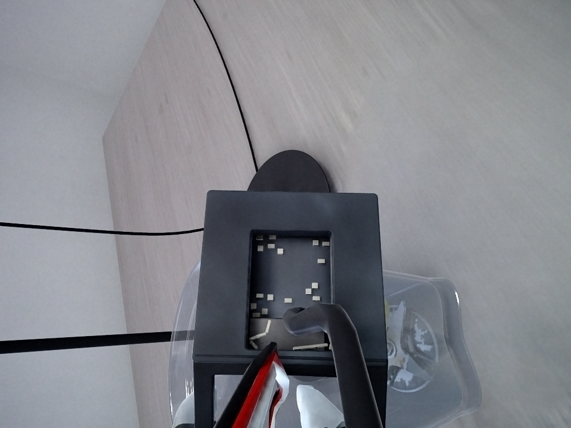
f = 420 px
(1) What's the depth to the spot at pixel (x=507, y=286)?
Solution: 333mm.
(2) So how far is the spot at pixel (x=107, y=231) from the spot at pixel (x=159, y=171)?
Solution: 458mm.
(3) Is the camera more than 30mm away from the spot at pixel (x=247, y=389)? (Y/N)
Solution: Y.
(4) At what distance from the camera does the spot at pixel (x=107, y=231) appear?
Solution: 444mm.
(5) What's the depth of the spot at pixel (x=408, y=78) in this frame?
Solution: 432mm.
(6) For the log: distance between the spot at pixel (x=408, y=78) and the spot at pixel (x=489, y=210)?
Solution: 165mm.
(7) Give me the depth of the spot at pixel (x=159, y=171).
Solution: 883mm.
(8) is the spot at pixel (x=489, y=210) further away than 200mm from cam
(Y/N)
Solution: Y.
